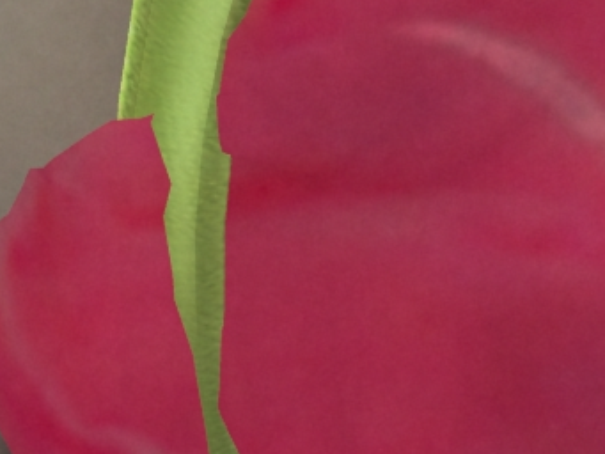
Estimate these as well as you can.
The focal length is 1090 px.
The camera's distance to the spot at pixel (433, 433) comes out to 229 mm.
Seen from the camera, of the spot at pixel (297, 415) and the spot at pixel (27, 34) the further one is the spot at pixel (27, 34).
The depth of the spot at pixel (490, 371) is 223 mm.
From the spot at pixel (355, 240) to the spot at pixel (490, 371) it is 40 mm.
